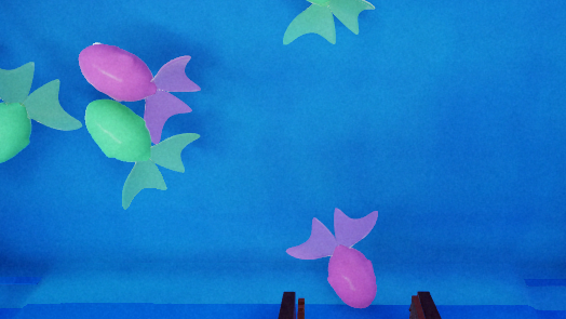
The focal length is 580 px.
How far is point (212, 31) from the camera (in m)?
0.218
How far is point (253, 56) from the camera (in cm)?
22.1
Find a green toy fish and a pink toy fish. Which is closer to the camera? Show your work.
Green toy fish: at (7, 133), depth: about 19.9 cm
Pink toy fish: at (354, 276), depth: about 22.0 cm
Comparison: 19.9 < 22.0
Closer to the camera: green toy fish
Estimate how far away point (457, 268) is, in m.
0.254
